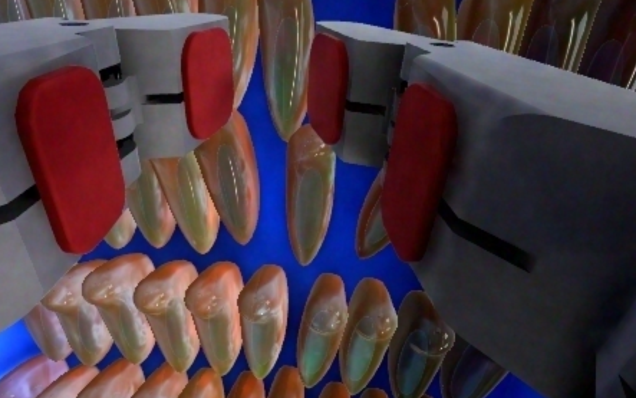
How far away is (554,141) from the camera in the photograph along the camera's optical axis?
44mm

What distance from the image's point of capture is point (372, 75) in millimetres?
99

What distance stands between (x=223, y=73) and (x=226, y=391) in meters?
0.254

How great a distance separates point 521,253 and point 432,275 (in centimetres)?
1.5

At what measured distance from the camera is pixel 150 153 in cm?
10.4

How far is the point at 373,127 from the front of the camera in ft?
0.347

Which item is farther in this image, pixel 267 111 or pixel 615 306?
pixel 267 111

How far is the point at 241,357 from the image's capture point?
0.905 ft

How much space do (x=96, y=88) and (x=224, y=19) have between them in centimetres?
6.7

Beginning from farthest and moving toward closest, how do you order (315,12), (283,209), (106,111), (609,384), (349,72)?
(283,209) > (315,12) > (349,72) > (106,111) > (609,384)

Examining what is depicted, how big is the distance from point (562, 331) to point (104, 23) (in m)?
0.103

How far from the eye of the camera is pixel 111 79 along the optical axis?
8.8 cm

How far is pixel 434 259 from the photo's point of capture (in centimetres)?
6.3

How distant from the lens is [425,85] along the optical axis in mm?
65

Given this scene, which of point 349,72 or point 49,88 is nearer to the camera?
point 49,88

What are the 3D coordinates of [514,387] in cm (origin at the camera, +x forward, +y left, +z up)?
(26.0, -13.3, -12.8)

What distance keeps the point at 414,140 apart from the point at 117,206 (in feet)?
0.195

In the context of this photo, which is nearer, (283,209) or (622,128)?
(622,128)

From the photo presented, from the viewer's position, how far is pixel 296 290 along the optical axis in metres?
0.259

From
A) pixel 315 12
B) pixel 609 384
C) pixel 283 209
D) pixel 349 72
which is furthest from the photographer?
pixel 283 209

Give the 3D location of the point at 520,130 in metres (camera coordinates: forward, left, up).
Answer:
(0.046, -0.024, 0.008)

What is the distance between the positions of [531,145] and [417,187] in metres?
0.021

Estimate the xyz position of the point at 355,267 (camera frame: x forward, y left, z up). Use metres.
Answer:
(0.252, -0.024, -0.046)
